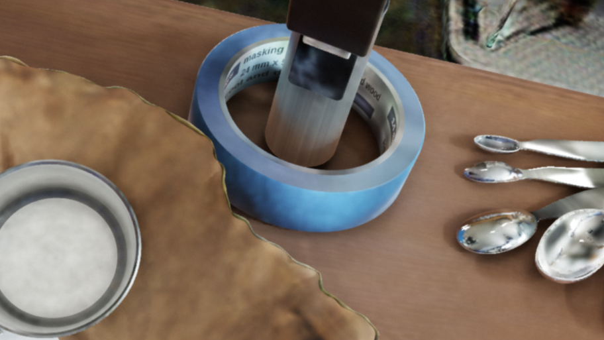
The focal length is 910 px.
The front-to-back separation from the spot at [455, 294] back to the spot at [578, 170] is 2.3 inches.
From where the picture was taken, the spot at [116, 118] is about 12.2 inches away.
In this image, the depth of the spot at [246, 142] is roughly 13.5 inches.
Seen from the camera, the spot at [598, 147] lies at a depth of 16.5 inches.
